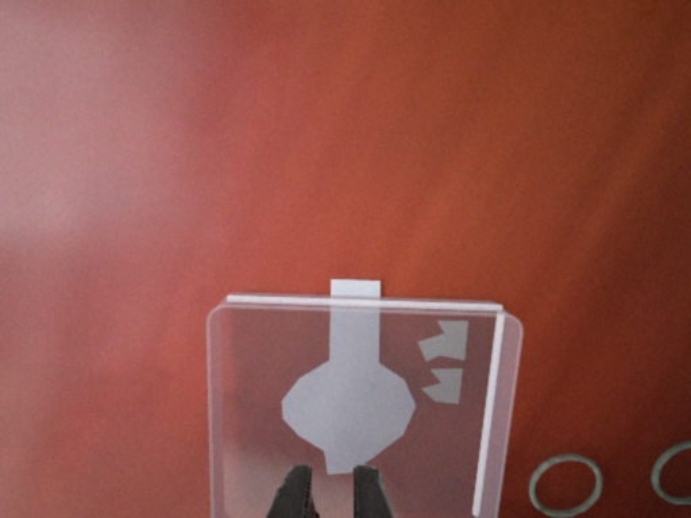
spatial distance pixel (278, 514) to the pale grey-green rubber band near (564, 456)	3.2 in
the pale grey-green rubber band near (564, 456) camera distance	4.5 in
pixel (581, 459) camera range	4.5 in
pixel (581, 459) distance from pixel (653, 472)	0.9 in
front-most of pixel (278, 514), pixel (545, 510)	Pixel (278, 514)
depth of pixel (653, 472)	4.6 in
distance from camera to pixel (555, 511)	4.7 in
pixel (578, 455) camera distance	4.5 in
